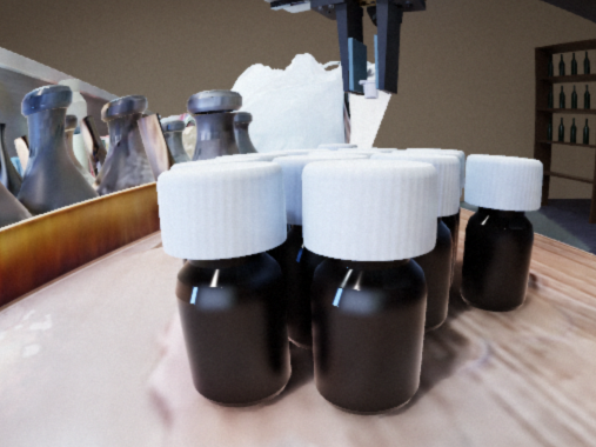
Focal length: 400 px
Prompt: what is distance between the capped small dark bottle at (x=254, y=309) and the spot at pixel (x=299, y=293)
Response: 27 millimetres

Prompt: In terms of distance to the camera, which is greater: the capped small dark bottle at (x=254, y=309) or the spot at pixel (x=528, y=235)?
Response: the spot at pixel (x=528, y=235)

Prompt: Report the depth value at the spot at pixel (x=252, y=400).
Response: 82 millimetres

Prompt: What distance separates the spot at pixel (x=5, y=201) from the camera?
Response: 168 millimetres

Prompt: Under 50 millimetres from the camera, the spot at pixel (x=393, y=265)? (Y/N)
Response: N

